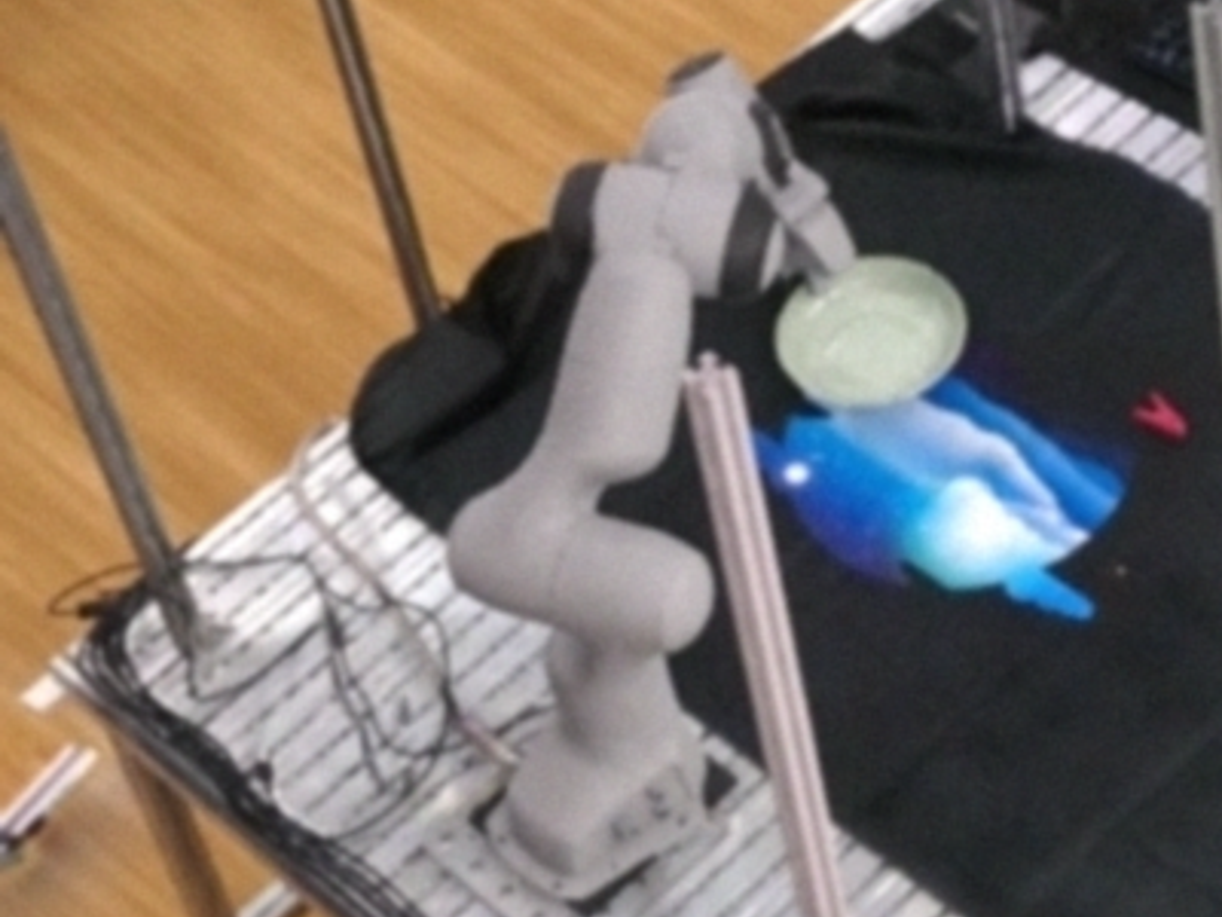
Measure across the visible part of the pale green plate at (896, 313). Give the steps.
True size ≈ 19.8 cm
Edges: (788, 373), (955, 295)
Size in the image = sqrt((955 - 788)^2 + (373 - 295)^2) = 184 px
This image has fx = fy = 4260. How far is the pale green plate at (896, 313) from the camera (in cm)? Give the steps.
Depth = focal length * true size / size in the image = 4260 * 19.8 / 184 = 458.4 cm
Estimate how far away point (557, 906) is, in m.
4.062
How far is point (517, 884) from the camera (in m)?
4.083
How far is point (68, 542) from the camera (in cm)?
538.5
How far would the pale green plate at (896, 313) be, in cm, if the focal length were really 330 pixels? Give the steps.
Depth = focal length * true size / size in the image = 330 * 19.8 / 184 = 35.5 cm
